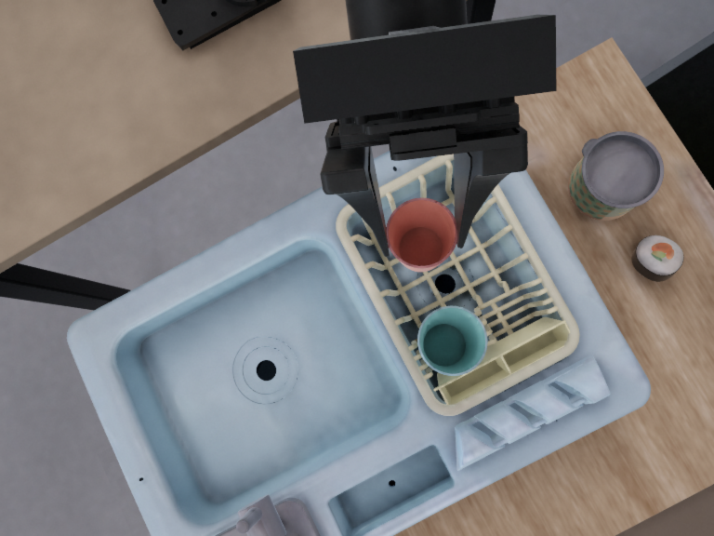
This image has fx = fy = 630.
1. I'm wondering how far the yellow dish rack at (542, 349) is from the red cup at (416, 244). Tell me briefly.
Roughly 0.157 metres in a straight line.
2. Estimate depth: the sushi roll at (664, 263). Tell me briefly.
About 0.534 metres.
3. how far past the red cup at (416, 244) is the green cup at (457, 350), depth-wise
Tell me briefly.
The green cup at (457, 350) is 0.083 metres farther back.
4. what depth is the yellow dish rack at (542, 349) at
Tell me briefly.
Its depth is about 0.515 metres.
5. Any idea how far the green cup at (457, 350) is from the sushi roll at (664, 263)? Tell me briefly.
I get 0.191 metres.
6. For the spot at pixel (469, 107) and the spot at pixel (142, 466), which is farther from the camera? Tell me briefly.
The spot at pixel (142, 466) is further away.
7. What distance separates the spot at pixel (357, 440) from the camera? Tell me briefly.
About 0.511 metres from the camera.
